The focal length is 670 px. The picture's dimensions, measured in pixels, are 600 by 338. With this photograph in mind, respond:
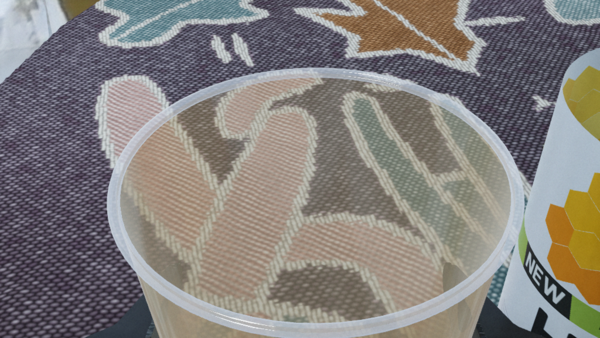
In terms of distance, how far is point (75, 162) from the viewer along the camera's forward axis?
1.061 ft

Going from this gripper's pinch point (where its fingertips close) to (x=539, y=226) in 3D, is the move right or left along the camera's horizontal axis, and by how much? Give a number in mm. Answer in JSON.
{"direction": "right", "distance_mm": 53}

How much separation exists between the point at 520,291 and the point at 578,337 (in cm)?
2.0

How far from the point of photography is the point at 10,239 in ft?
0.931

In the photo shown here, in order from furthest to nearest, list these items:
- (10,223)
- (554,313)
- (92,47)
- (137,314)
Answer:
(92,47)
(10,223)
(554,313)
(137,314)

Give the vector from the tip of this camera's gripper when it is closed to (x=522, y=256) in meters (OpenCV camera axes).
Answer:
(0.053, -0.002, 0.007)

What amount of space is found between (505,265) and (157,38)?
0.844 feet

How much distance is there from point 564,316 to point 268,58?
27.5 centimetres

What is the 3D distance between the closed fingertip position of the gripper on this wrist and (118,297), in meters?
0.121

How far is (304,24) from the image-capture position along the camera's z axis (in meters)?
0.431

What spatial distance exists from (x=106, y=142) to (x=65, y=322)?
0.371 ft

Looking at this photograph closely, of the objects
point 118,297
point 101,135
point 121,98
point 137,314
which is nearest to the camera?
point 137,314

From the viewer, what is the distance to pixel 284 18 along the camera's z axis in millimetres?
439

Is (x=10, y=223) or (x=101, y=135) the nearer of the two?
(x=10, y=223)

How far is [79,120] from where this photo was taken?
0.351m

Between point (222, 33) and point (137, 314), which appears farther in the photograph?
point (222, 33)

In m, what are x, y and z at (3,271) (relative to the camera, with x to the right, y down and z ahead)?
(-0.119, 0.041, 0.269)

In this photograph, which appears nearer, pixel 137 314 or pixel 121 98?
pixel 137 314

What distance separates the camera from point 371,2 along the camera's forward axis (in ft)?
1.499

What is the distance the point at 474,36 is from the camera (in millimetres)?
421

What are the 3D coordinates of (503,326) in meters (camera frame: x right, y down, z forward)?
(0.040, 0.031, 0.131)

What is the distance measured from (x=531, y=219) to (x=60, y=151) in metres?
0.242

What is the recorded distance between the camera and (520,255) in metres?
0.171

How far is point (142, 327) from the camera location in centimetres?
13.1

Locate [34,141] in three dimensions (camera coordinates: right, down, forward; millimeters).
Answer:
(-133, -14, 337)

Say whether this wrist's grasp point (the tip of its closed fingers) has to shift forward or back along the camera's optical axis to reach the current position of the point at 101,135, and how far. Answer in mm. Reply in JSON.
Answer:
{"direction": "forward", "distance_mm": 178}

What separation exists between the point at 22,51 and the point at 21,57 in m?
0.016
